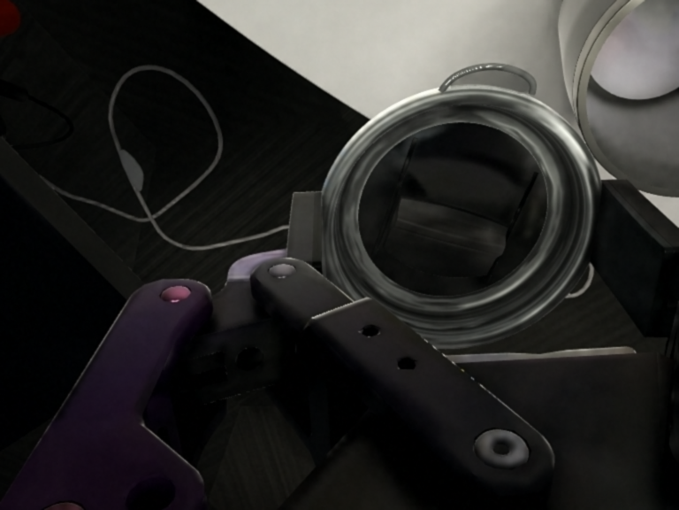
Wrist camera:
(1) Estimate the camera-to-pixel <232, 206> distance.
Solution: 126.5 centimeters.
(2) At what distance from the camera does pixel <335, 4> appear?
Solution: 34.4 centimeters.
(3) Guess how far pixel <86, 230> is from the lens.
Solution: 29.0 centimeters.
